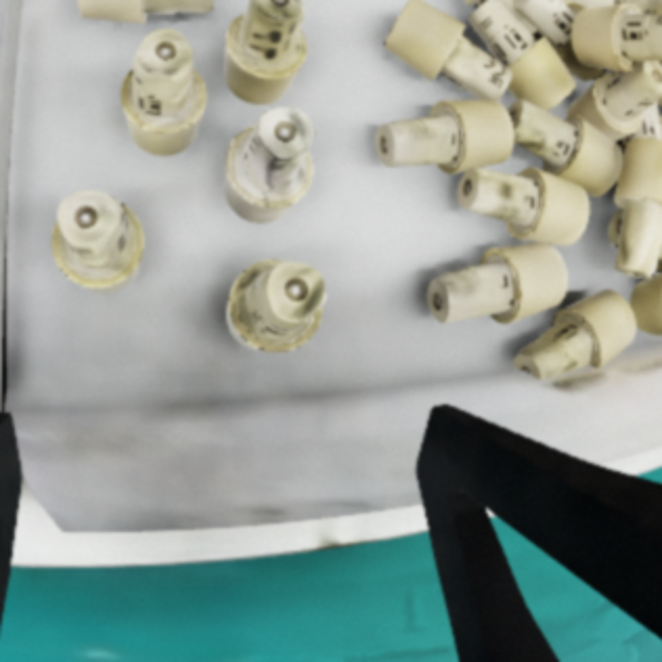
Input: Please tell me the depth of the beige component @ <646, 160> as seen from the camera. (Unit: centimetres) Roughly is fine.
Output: 17 cm.
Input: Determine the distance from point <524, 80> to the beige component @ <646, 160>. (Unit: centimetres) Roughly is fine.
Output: 5 cm.
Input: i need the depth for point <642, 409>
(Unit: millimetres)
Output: 167 mm.
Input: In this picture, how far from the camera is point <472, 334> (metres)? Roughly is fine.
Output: 0.18 m.
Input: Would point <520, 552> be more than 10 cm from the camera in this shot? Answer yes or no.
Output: Yes.
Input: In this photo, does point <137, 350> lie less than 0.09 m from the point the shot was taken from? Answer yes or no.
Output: No.
